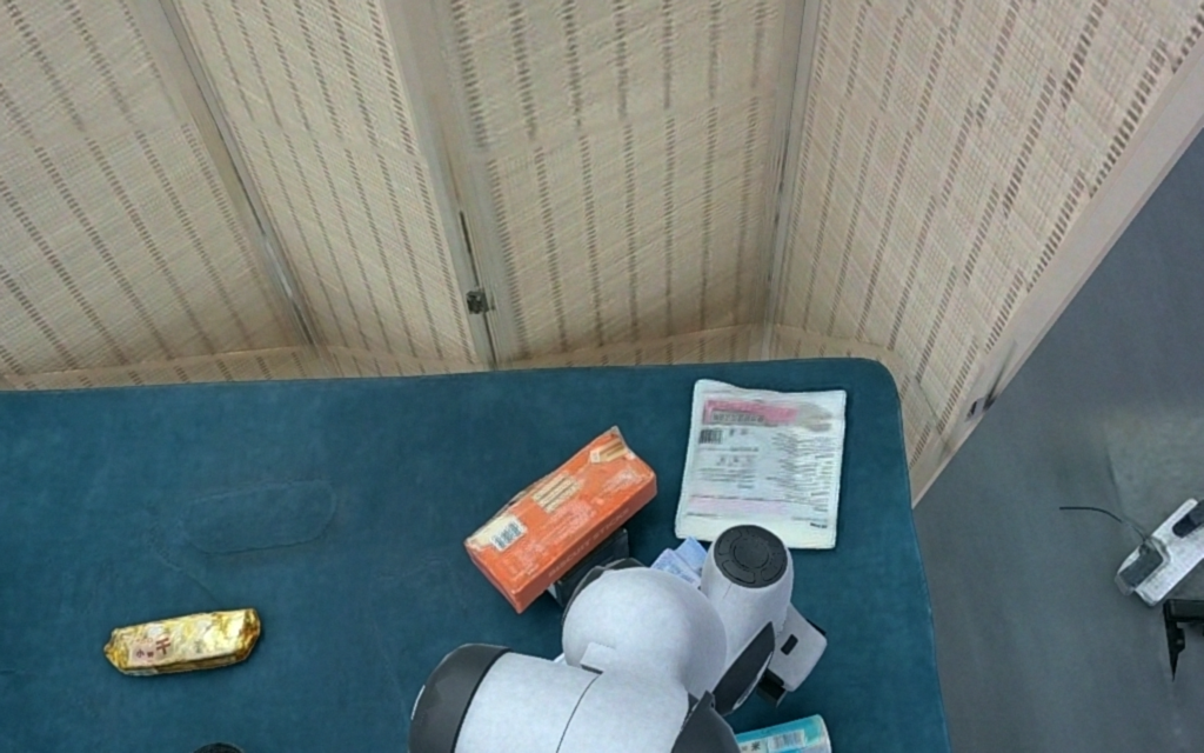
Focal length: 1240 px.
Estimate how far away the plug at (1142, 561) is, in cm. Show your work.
True size ≈ 10.1 cm
Edge pixels: (1118, 587), (1156, 548)
Size in the image = sqrt((1156 - 1118)^2 + (587 - 548)^2) = 54 px
Distance from the camera = focal length * true size / size in the image = 1240 * 10.1 / 54 = 231.9 cm
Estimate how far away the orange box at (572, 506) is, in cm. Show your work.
True size ≈ 22.4 cm
Edge pixels: (489, 579), (633, 454)
Size in the image = sqrt((633 - 489)^2 + (579 - 454)^2) = 191 px
Distance from the camera = focal length * true size / size in the image = 1240 * 22.4 / 191 = 145.4 cm
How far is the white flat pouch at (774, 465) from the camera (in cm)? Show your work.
True size ≈ 19.6 cm
Edge pixels: (686, 458), (840, 471)
Size in the image = sqrt((840 - 686)^2 + (471 - 458)^2) = 155 px
Distance from the camera = focal length * true size / size in the image = 1240 * 19.6 / 155 = 156.8 cm
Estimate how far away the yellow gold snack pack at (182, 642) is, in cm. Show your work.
True size ≈ 18.6 cm
Edge pixels: (104, 652), (258, 634)
Size in the image = sqrt((258 - 104)^2 + (652 - 634)^2) = 155 px
Distance from the camera = focal length * true size / size in the image = 1240 * 18.6 / 155 = 148.8 cm
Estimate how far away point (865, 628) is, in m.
1.492
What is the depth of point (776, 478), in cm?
156.9
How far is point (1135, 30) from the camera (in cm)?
106.7
